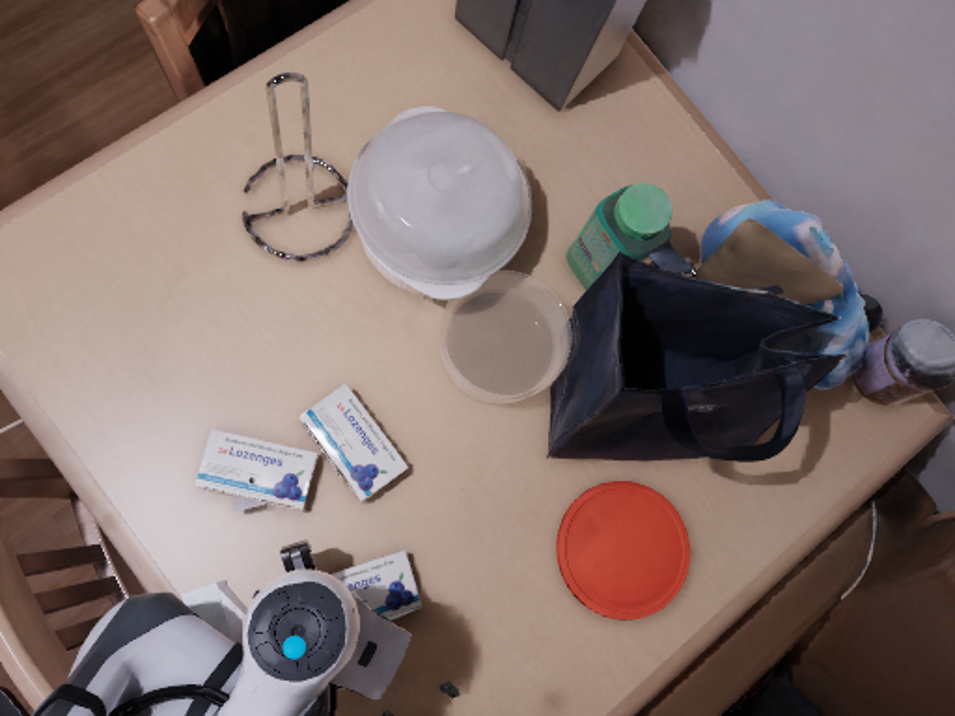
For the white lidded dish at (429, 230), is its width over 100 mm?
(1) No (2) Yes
(2) Yes
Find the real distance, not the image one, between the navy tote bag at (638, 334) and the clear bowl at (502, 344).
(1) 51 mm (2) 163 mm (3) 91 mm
(2) 163 mm
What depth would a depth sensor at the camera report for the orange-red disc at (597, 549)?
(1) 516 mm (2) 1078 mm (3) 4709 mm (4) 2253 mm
(2) 1078 mm
